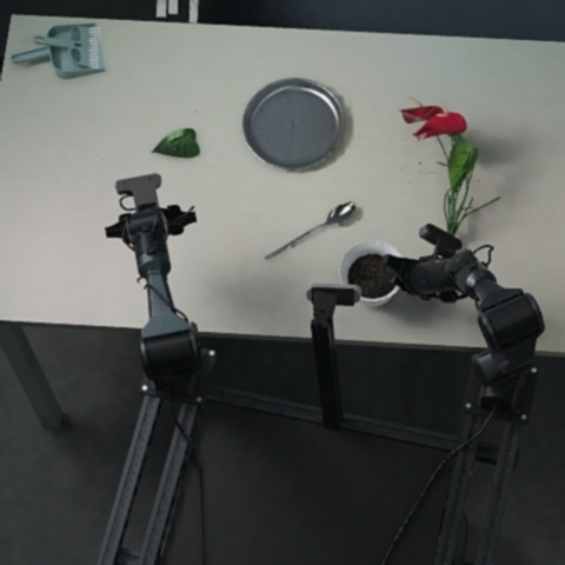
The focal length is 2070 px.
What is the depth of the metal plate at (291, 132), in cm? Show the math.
Real size ~ 20.0 cm
Edge pixels: (242, 123), (344, 123)
Size in the image = 344 - 242 = 102 px
Depth = focal length * real size / size in the image = 2070 * 20.0 / 102 = 405.9 cm
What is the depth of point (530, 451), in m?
4.576
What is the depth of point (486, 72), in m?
4.097
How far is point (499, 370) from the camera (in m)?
3.626
